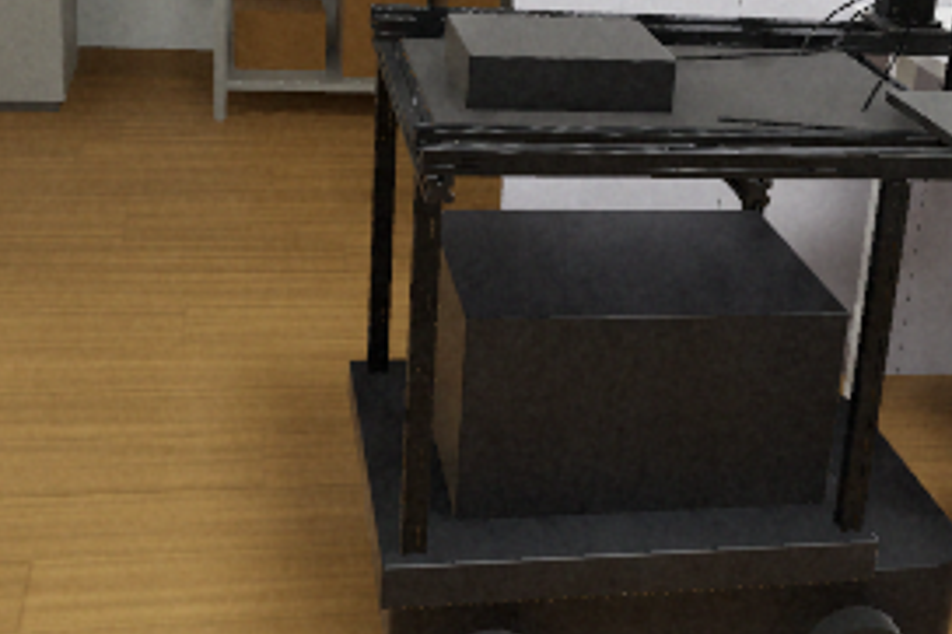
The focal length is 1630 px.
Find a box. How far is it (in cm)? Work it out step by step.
Pixel: (502, 61)
Edges: (445, 63), (675, 63)
Apparent size = 675 - 445 = 230 px
Actual size ≈ 30.6 cm
Distance = focal length * actual size / apparent size = 1630 * 30.6 / 230 = 216.9 cm
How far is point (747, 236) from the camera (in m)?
2.361
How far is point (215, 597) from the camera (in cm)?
231.0
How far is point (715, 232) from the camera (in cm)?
236.4
